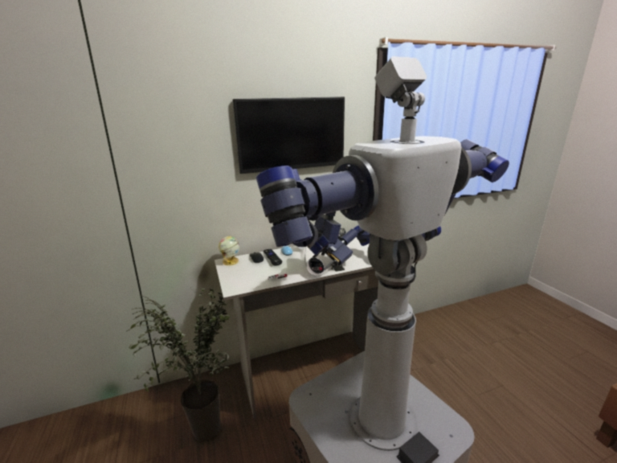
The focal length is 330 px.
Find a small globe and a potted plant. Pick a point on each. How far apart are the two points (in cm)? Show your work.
Small globe: pixel (224, 245), depth ≈ 158.5 cm
Potted plant: pixel (204, 402), depth ≈ 150.9 cm
Offset in the image plane ≈ 72.1 cm
Depth offset = 158.5 − 150.9 = 7.6 cm
Straight-line distance = √(offset in the image plane² + depth offset²) = √(72.1² + 7.6²) = 72.5 cm
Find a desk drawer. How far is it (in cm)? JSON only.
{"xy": [364, 279], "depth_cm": 162.3}
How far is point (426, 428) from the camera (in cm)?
127.2
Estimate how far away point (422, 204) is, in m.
0.881
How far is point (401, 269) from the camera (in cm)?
101.6
